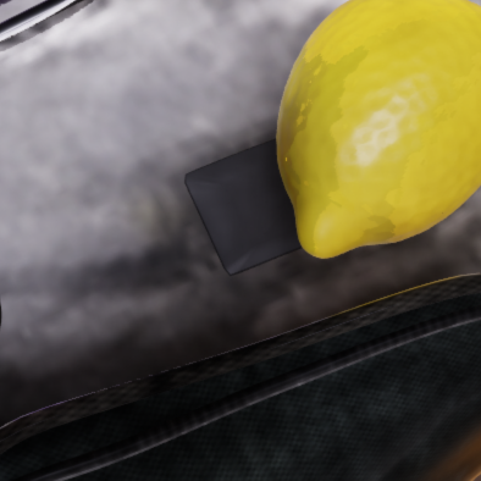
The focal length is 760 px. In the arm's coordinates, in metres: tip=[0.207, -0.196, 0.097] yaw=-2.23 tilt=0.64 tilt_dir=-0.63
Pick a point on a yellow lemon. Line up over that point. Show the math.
Yellow lemon: at (366, 119)
Where the gripper would land: (279, 325)
Gap right in the image ≈ 0.021 m
Gap up in the image ≈ 0.045 m
Image right, in the arm's axes = (cos(yaw), sin(yaw)) = (cos(-2.23), sin(-2.23)) = (-0.612, -0.790)
Image up, in the arm's axes = (-sin(yaw), cos(yaw)) = (0.790, -0.612)
Move = gap right · image right + gap up · image up = 0.021 · (-0.612, -0.790) + 0.045 · (0.790, -0.612) = (0.023, -0.044) m
Goal = tip + move = (0.207, -0.196) + (0.023, -0.044) = (0.230, -0.240) m
Length of the move = √(0.023² + (-0.044)²) = 0.050 m
Lined up before the move (within 0.02 m)? 0.050 ≥ 0.02, so no
